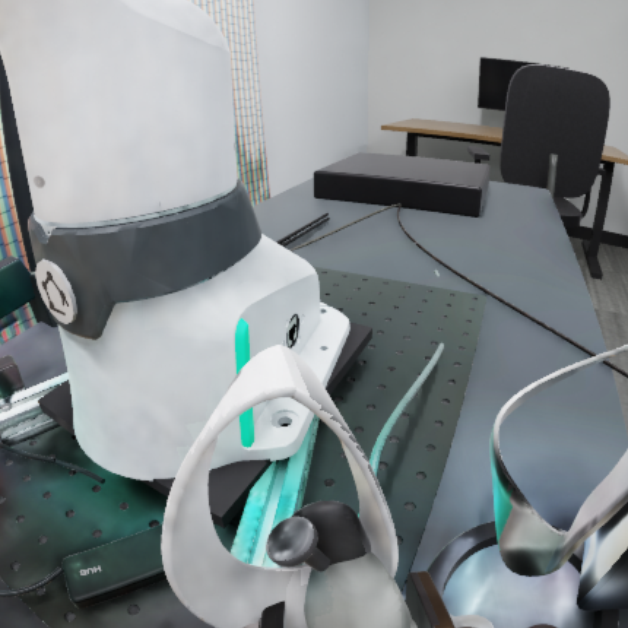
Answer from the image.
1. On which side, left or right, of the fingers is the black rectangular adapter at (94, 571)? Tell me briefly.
Left, judging by the image.
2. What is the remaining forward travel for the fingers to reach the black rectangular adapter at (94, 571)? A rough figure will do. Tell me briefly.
About 4 cm along the axis.
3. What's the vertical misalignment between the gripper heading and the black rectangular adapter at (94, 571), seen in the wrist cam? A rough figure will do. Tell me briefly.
Go 3 cm down.
